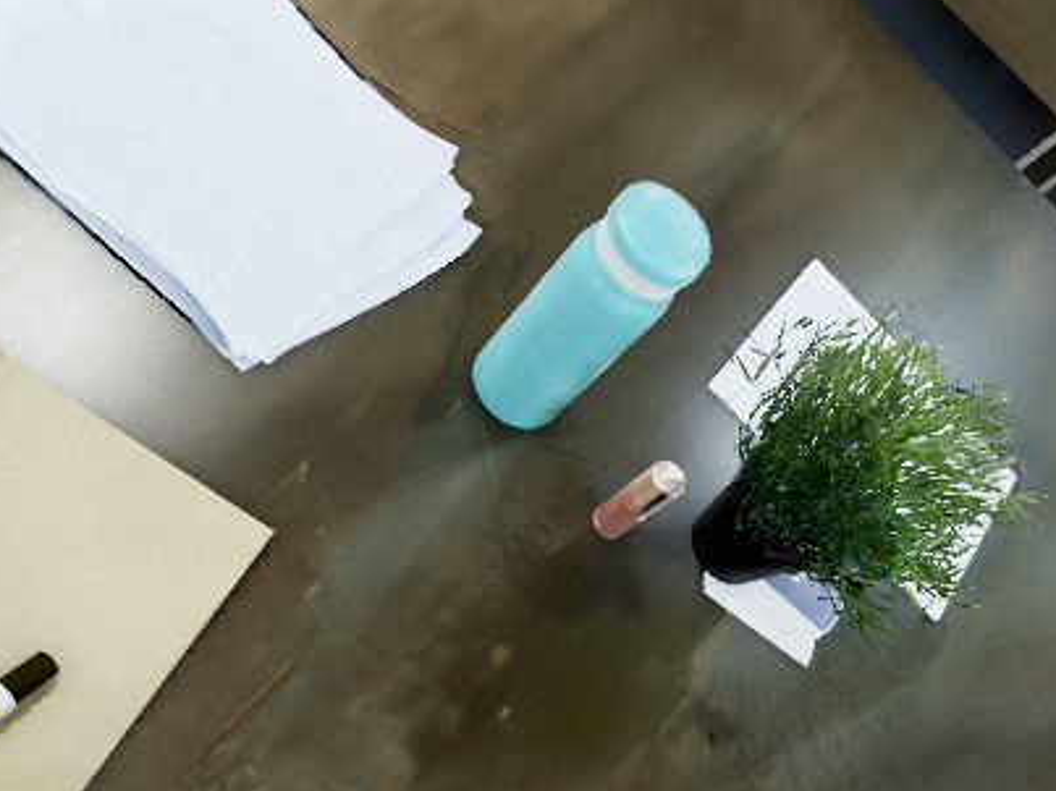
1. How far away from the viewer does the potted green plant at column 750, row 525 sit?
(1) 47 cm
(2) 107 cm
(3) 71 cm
3
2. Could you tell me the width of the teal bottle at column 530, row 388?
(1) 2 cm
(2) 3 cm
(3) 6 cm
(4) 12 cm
3
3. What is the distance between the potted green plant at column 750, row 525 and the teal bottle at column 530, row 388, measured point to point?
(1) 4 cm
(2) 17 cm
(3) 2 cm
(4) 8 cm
2
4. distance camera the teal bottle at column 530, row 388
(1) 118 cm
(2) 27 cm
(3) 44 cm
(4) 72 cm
4
